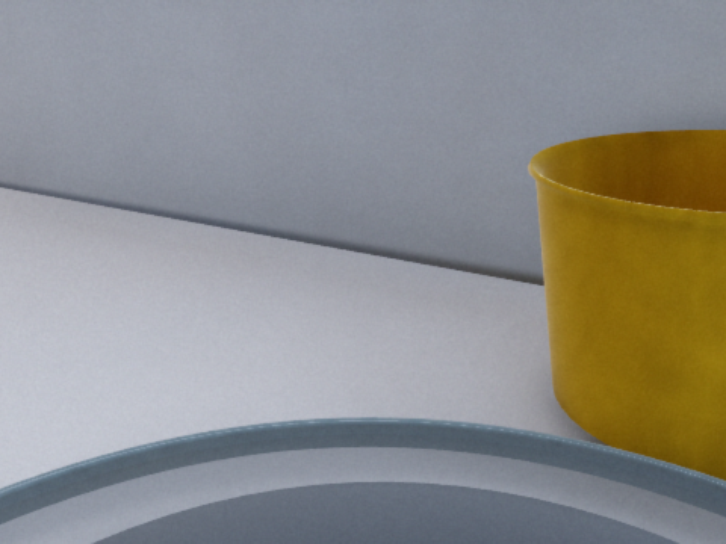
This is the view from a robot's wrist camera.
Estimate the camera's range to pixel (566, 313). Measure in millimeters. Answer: around 267 mm
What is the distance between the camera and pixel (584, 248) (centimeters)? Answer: around 24.6 cm
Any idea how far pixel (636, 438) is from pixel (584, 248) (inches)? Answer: around 2.7 in
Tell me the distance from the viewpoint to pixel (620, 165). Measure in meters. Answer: around 0.328 m
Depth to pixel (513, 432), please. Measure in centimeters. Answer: around 22.9 cm
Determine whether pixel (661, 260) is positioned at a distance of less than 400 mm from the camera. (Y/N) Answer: Y
